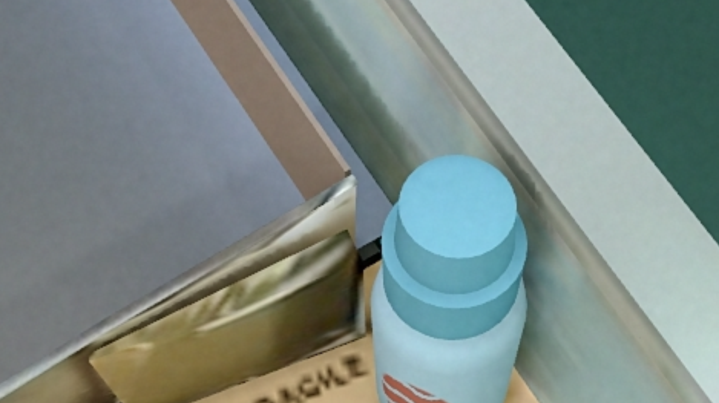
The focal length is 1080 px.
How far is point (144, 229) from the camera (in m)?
0.60
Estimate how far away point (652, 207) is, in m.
0.41
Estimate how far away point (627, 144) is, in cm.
41.4
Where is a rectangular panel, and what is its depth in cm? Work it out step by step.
Position in the image: (316, 285)
Opposite edges: (118, 398), (363, 279)
Apparent size = √((363 − 118)² + (398 − 279)²) = 272 px
True size ≈ 13.2 cm
Depth = focal length × true size / apparent size = 1080 × 13.2 / 272 = 52.4 cm
